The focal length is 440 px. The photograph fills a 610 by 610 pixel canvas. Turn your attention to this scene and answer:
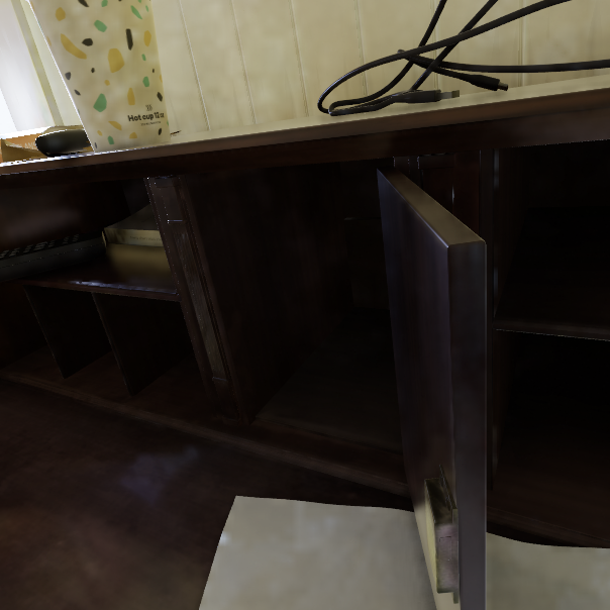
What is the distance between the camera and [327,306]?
524 millimetres

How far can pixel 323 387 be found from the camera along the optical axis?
0.437 m

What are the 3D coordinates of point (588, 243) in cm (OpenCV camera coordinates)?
(22.0, -4.8, 32.6)

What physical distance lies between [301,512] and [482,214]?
236 mm

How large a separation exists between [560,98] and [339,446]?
0.288 meters

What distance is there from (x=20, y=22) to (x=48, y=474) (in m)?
0.710

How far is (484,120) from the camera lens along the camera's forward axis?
193 mm

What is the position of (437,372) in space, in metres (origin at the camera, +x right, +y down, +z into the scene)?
(0.043, 0.021, 0.141)

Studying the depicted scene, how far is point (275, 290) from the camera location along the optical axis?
426 mm

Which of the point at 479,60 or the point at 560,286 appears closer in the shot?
the point at 560,286

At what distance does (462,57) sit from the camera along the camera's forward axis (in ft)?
1.433

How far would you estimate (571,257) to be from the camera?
30.9cm

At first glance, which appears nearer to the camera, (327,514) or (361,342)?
(327,514)

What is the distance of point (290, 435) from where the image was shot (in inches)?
15.25

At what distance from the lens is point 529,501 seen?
28.9cm

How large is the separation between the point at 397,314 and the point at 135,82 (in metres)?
0.258

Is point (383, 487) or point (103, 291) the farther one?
point (103, 291)
